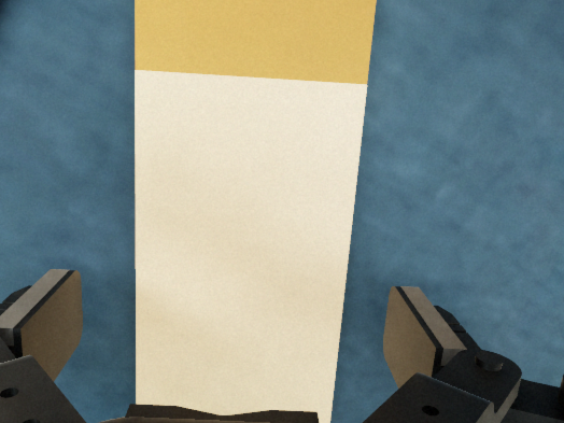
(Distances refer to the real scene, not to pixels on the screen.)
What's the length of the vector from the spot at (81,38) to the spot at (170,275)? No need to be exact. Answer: 8 centimeters
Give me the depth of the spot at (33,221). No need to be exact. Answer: 16 centimeters
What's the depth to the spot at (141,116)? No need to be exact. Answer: 16 centimeters
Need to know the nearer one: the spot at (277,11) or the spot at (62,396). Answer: the spot at (62,396)
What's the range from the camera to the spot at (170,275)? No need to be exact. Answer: 17 centimeters
